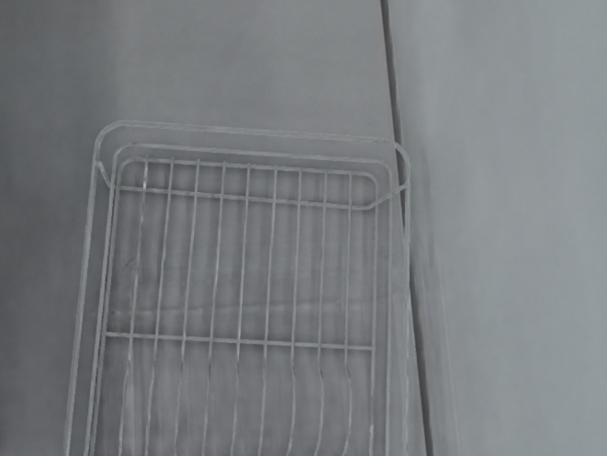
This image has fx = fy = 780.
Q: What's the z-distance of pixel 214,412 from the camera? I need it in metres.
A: 0.788m.
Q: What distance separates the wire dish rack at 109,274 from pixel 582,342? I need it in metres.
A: 0.467m.
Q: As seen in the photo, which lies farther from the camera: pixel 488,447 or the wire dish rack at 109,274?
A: The wire dish rack at 109,274.
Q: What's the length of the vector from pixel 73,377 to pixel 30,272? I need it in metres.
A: 0.158m.
